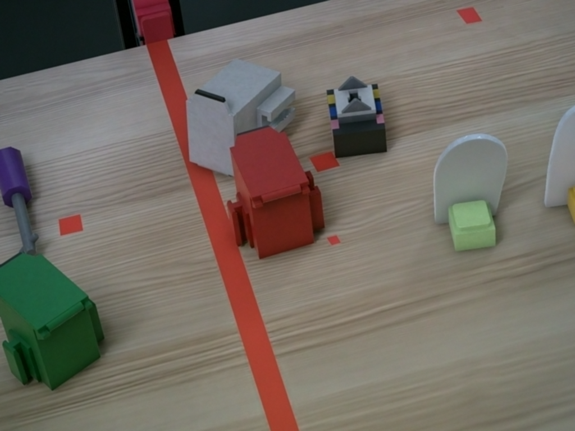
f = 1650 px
Can you estimate how long the red container near [290, 212] is? Answer in cm. Tell me briefly.
Roughly 10 cm.
I'm curious how wide the block near [363, 111] is. Answer in cm. Tell me briefly.
Just about 4 cm.
Tell me the distance between the camera and the block near [363, 111]. Answer in cm. Tell me briefly.
About 137 cm.
